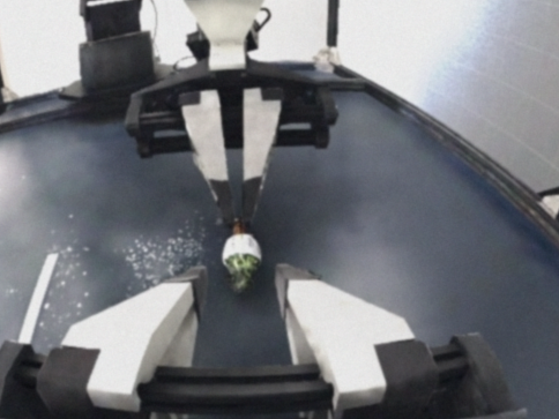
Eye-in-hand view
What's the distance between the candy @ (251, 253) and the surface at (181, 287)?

Approx. 71 mm.

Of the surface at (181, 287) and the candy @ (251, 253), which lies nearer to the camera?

The surface at (181, 287).

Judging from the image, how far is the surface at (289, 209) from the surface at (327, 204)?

Approx. 32 mm.

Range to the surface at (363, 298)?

Approx. 193 mm.

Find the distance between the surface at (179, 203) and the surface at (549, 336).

Approx. 296 mm.

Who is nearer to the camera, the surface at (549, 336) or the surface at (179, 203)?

The surface at (549, 336).

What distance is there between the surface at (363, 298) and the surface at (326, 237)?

Approx. 59 mm.

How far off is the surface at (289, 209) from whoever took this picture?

Approx. 265 mm.

